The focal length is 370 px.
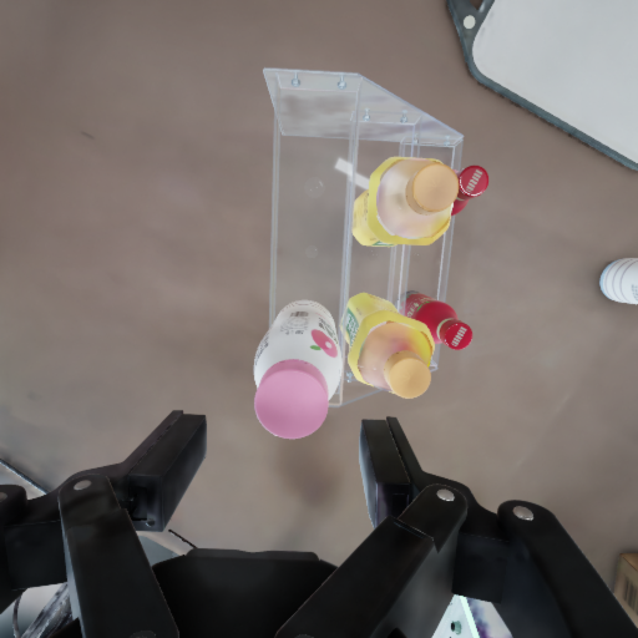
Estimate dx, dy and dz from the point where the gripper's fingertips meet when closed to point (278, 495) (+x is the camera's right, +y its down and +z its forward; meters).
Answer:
(-0.050, 0.236, 0.421)

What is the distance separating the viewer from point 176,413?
0.155 m

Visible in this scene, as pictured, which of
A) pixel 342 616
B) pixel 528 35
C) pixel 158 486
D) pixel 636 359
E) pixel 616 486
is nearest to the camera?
pixel 342 616

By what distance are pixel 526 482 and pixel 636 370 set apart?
0.783 ft

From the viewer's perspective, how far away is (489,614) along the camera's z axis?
0.548 meters

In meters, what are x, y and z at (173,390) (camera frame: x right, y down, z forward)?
(-0.222, 0.110, 0.558)

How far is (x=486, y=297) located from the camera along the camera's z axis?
53.3 centimetres

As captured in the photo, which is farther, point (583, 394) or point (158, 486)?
point (583, 394)

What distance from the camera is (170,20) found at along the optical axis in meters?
0.469

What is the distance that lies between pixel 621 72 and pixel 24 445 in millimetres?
1002

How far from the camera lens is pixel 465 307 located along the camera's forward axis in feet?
1.757

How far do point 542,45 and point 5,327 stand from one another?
83.4cm

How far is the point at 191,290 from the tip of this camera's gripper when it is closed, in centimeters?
41.0

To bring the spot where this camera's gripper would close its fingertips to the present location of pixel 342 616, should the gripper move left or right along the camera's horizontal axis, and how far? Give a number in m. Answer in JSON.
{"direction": "right", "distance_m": 0.019}

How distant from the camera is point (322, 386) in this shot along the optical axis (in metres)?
0.186

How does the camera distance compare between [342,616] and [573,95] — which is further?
[573,95]

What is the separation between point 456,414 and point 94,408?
1.838 feet

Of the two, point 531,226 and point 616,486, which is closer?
point 531,226

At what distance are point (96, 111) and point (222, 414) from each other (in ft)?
1.497

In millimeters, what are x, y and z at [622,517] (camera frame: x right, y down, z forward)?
(497, 325, 598)

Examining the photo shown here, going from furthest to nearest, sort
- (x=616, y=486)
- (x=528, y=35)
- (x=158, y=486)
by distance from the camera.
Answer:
1. (x=616, y=486)
2. (x=528, y=35)
3. (x=158, y=486)

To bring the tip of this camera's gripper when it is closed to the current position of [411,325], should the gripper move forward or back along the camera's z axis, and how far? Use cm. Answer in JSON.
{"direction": "forward", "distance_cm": 11.6}

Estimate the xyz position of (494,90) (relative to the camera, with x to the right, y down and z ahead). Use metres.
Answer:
(0.232, -0.303, 0.484)

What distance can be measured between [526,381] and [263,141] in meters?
0.520

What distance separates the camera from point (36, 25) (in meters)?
0.470

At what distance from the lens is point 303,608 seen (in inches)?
2.48

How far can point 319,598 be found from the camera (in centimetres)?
6.5
